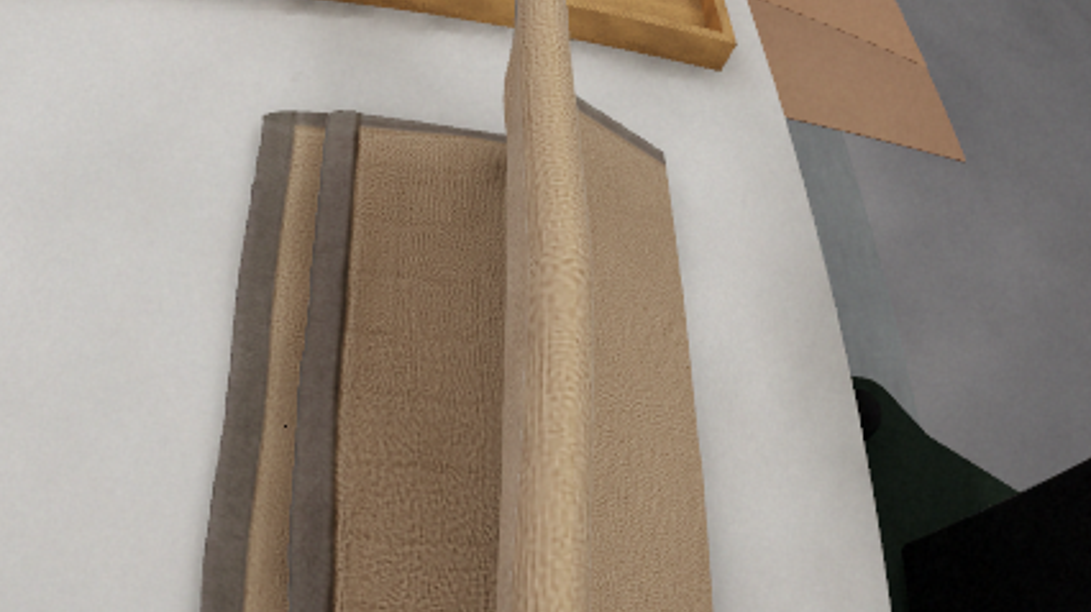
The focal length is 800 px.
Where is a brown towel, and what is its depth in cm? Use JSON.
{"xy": [492, 605], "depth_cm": 28.5}
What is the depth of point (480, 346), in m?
0.339
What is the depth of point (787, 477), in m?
0.353
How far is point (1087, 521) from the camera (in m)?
0.610
